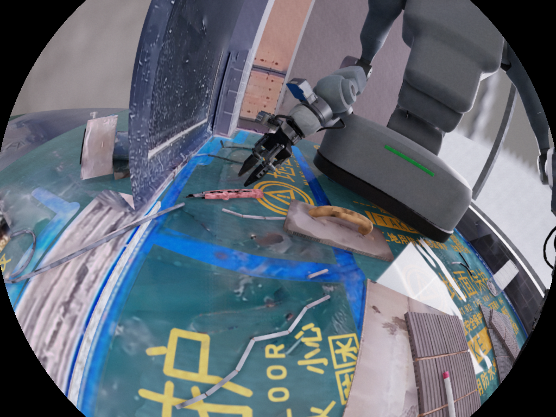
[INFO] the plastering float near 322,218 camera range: 0.460 metres
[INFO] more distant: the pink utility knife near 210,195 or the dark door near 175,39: The pink utility knife
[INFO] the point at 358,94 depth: 0.428 metres
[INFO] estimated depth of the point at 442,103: 0.334 metres
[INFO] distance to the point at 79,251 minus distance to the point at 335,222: -0.290 metres
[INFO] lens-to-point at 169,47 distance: 0.225 metres
